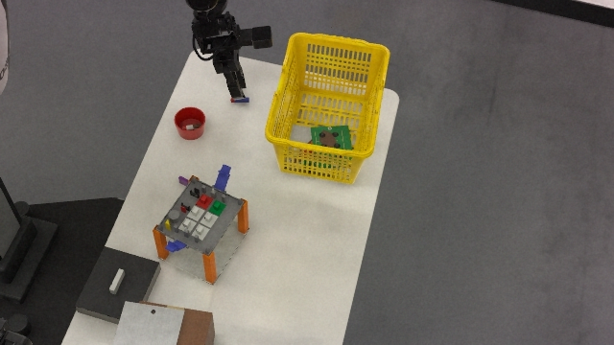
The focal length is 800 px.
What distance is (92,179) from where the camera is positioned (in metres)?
2.77

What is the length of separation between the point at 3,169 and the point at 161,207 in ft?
3.59

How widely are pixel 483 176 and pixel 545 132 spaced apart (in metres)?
0.33

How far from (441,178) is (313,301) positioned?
1149 millimetres

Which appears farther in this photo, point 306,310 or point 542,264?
point 542,264

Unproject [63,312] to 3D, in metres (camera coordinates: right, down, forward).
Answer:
(-0.667, 0.386, 2.189)

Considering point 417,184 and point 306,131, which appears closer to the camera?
point 306,131

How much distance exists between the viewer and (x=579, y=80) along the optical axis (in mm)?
3125

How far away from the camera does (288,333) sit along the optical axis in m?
1.78

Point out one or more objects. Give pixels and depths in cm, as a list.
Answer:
- yellow basket [298,66]: 210.1 cm
- red container [180,120]: 207.5 cm
- carton [197,325]: 165.3 cm

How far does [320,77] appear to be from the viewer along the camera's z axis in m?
2.12

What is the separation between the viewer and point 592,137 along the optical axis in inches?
117.08

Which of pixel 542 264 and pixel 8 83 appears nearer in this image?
pixel 542 264

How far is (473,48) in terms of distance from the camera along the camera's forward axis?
10.481 ft

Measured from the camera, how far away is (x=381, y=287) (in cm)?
259.5

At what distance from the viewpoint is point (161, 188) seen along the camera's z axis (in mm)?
1974

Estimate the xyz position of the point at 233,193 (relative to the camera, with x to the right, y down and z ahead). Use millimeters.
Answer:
(-182, 51, 1976)

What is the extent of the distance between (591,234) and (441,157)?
0.58m
